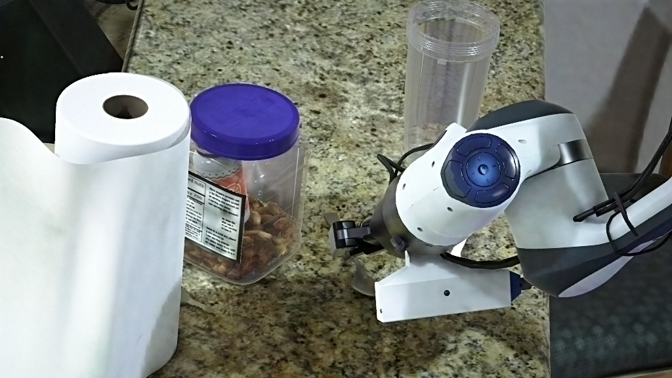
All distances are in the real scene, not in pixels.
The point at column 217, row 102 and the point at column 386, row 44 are 0.5 m apart.
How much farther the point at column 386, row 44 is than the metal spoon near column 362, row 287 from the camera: 0.4 m.
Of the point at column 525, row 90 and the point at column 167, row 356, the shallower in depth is the point at column 167, row 356.
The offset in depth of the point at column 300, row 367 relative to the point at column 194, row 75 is -0.4 m.
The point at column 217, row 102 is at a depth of 2.6 m.
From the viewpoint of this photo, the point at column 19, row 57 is 2.9 m away.
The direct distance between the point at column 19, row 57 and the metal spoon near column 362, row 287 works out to 0.5 m.
